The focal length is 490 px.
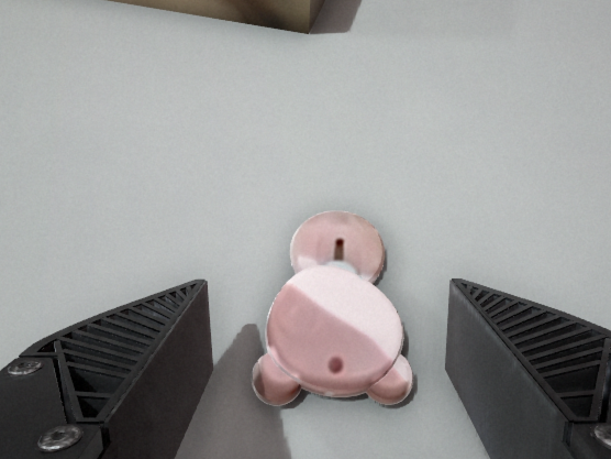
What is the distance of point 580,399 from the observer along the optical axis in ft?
0.239

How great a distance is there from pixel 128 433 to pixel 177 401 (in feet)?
0.087

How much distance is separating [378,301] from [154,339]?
73 millimetres

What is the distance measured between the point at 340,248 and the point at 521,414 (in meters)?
0.089

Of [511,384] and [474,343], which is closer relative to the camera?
[511,384]

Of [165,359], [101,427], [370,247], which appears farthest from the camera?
[370,247]

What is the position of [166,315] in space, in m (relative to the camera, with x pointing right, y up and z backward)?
(-0.030, -0.019, -0.107)

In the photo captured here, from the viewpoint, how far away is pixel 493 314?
0.341 ft

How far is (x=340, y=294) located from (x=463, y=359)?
0.145 feet

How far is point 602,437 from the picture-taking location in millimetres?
62

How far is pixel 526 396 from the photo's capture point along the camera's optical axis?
3.12 inches

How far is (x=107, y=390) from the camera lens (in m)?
0.083

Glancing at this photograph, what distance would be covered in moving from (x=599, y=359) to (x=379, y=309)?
66mm

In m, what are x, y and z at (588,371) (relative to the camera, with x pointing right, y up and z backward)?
(0.049, -0.024, -0.082)

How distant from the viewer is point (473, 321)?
108 millimetres

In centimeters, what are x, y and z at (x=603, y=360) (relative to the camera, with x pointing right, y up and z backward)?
(5.2, -2.3, -8.3)

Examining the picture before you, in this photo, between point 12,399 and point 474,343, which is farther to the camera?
point 474,343

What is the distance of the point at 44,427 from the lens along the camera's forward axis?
6.8cm

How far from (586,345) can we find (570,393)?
0.021 meters

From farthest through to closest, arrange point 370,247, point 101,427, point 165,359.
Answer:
point 370,247 > point 165,359 > point 101,427

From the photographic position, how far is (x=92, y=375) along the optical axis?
8.4 cm

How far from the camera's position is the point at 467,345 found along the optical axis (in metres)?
0.112

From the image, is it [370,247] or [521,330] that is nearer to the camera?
[521,330]
